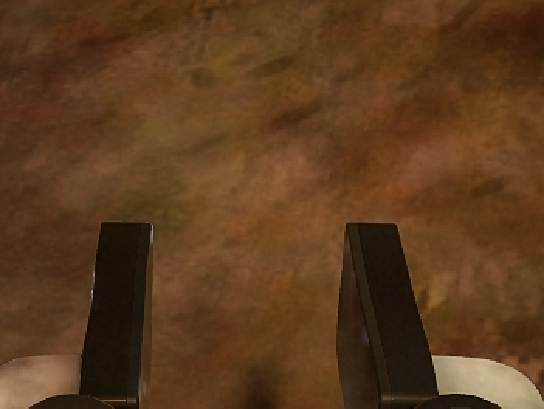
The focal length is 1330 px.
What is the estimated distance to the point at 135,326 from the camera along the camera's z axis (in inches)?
6.04

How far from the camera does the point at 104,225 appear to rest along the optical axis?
0.17 metres

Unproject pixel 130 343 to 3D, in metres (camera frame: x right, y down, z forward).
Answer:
(-0.016, 0.016, 0.150)

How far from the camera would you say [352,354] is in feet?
0.55

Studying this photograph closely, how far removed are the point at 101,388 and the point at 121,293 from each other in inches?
0.71

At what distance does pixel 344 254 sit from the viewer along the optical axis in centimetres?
17.6

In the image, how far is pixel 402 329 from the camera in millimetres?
155

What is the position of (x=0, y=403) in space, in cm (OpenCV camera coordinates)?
(-3.0, 2.2, 14.5)

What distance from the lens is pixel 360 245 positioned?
0.557 ft

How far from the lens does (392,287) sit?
16.2 centimetres

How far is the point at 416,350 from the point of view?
15.2cm

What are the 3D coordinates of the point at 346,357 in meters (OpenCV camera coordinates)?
(0.010, 0.020, 0.173)

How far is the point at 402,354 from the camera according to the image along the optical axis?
151 millimetres

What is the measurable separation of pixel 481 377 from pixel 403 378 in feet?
0.04
